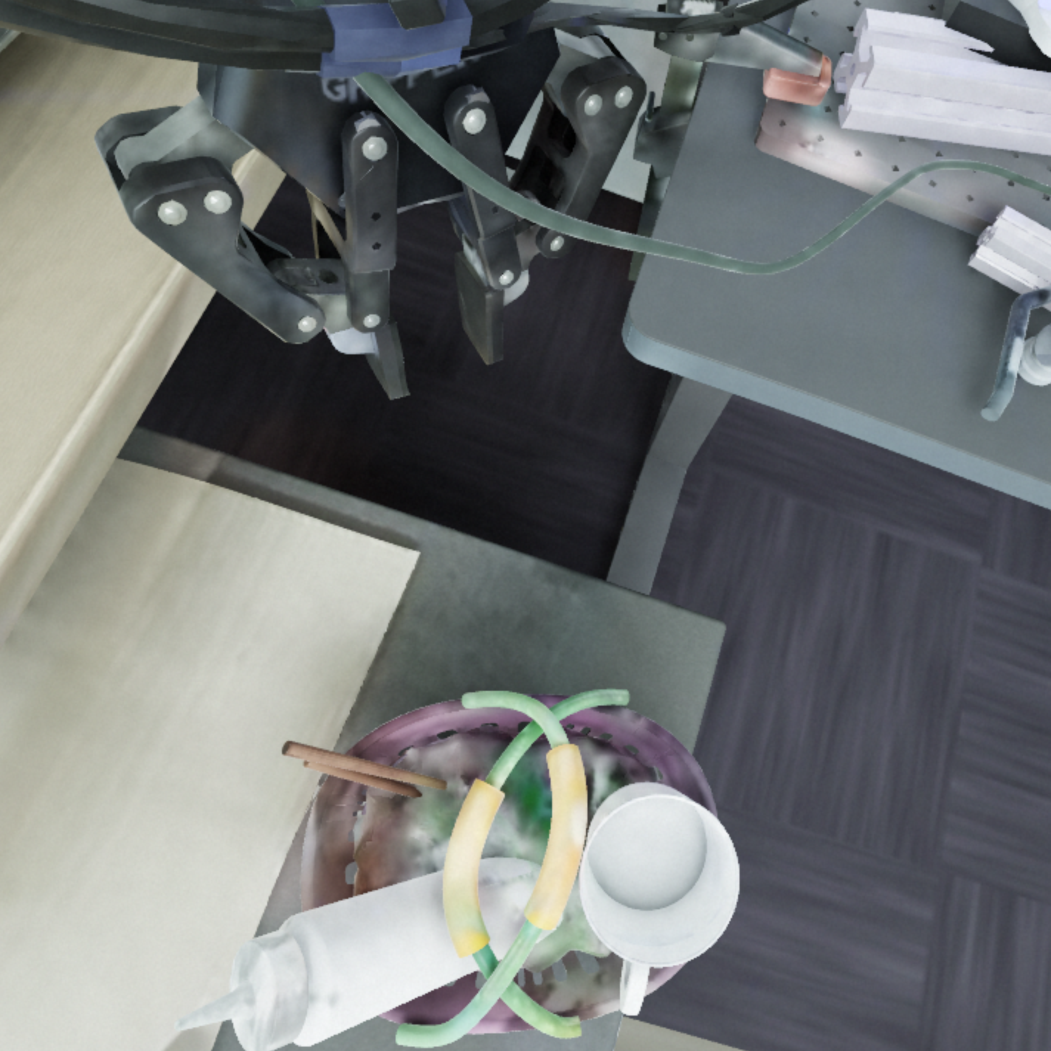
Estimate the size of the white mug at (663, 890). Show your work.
Physical span ≈ 8.5 cm
Endpoints: (624, 786), (689, 960)
Span in the image = sqrt((689 - 624)^2 + (960 - 786)^2) = 186 px
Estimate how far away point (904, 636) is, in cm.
116.8
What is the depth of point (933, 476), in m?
1.26
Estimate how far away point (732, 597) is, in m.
1.14
